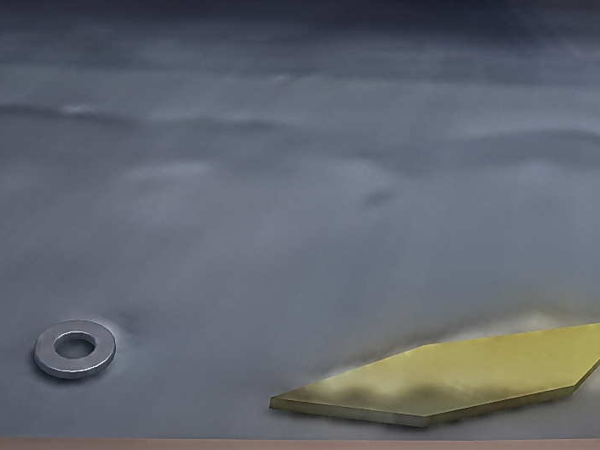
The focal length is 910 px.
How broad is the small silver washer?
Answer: 1.6 cm.
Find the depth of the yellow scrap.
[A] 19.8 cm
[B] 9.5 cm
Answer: A
